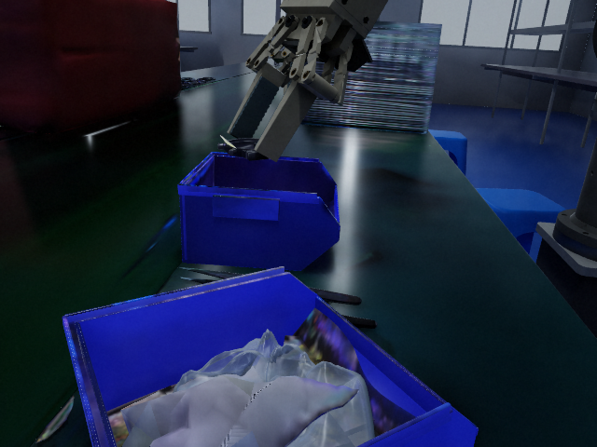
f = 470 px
**Relative to the camera, is pixel <595, 300> farther off than pixel <11, 263>?
[A] No
[B] Yes**
[B]

**Between pixel <65, 363> and pixel <99, 206>, what's the distance?
[A] 25.3cm
[B] 50.8cm**
[A]

**Checking: how far is the large blue tray @ <112, 352> from my camera right now?
[A] 12.3cm
[B] 30.0cm
[C] 7.9cm
[D] 19.2cm**
[D]

**What's the distance from my viewpoint to the small blue tray @ <222, 222>?
[A] 75.3cm
[B] 34.6cm**
[B]

**i need the depth for pixel <99, 206>
[A] 26.4cm
[B] 46.9cm
[C] 83.2cm**
[B]

**Identify the one closer to the camera: pixel <65, 363> or pixel <237, 226>.
[A] pixel <237, 226>
[B] pixel <65, 363>**
[B]

**Depth-wise, which is further back, pixel <401, 157> or pixel <508, 438>?
[A] pixel <401, 157>
[B] pixel <508, 438>**
[A]

